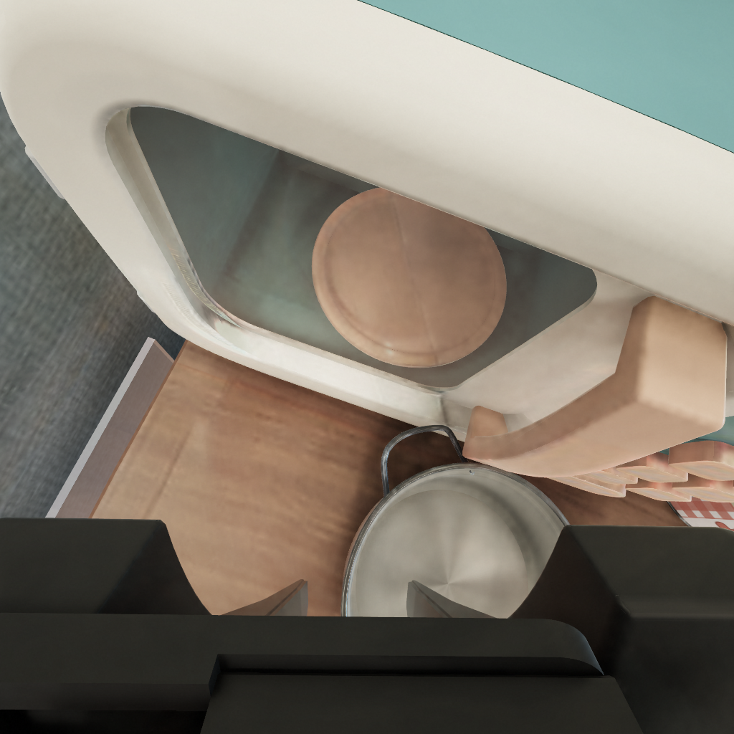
<question>Tell me the distance from the camera to pixel (710, 49).</question>
<answer>The depth is 2.4 inches.</answer>
<question>Given 20 inches, is pixel (550, 479) nearer the camera than that?</question>
<answer>Yes</answer>
<question>Pixel (100, 365) and pixel (489, 474): which of them is farther from the lens?</question>
<answer>That's pixel (100, 365).</answer>
